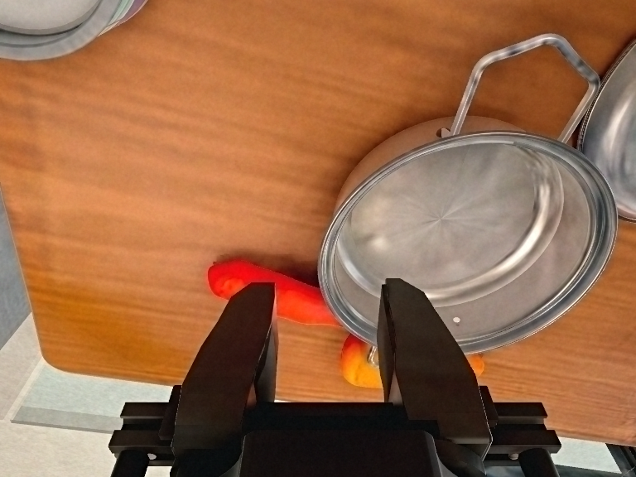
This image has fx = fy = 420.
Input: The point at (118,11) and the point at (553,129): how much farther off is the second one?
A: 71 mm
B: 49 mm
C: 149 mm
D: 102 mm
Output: B: 49 mm
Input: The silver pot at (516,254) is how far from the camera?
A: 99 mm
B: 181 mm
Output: B: 181 mm
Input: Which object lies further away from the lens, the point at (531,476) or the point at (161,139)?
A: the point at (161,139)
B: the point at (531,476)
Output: A: the point at (161,139)
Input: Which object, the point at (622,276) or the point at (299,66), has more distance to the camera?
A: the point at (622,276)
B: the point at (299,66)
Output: A: the point at (622,276)
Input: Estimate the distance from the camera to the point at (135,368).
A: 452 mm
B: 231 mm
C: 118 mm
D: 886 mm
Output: B: 231 mm
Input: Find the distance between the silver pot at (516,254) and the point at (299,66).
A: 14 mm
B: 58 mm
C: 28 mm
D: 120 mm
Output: D: 120 mm
